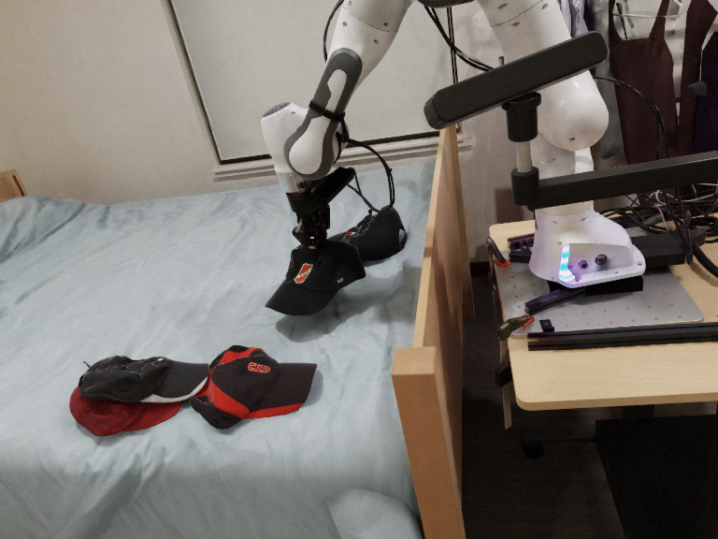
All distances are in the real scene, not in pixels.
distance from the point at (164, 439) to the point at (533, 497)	117 cm
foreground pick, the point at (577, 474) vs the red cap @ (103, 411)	the red cap @ (103, 411)
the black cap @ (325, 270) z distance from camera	126 cm
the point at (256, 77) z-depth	259 cm
